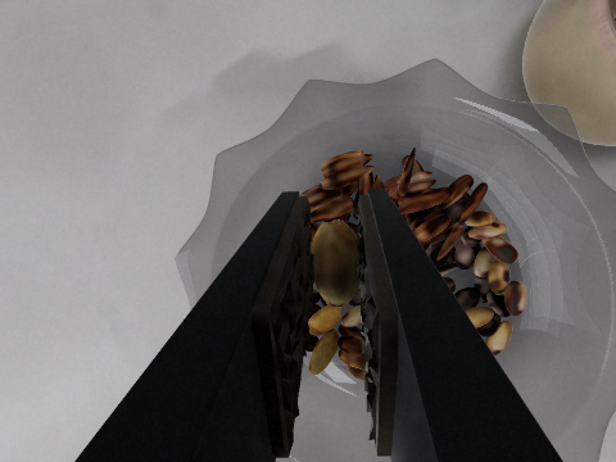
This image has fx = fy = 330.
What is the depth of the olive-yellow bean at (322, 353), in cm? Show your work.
Actual size ≈ 2.4 cm
Endpoints: (311, 373), (336, 331)
Size in pixels = √((336 - 311)² + (373 - 331)²) = 49 px
Distance = focal length × actual size / size in pixels = 330 × 2.4 / 49 = 16.2 cm
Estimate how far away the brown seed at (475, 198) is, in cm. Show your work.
Actual size ≈ 2.2 cm
Endpoints: (460, 224), (485, 182)
Size in pixels = √((485 - 460)² + (224 - 182)²) = 49 px
Distance = focal length × actual size / size in pixels = 330 × 2.2 / 49 = 14.8 cm
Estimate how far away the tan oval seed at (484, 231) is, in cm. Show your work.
Actual size ≈ 1.7 cm
Endpoints: (469, 236), (506, 226)
Size in pixels = √((506 - 469)² + (236 - 226)²) = 38 px
Distance = focal length × actual size / size in pixels = 330 × 1.7 / 38 = 14.8 cm
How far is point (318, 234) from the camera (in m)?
0.086
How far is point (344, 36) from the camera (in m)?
0.178
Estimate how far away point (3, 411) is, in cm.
22.9
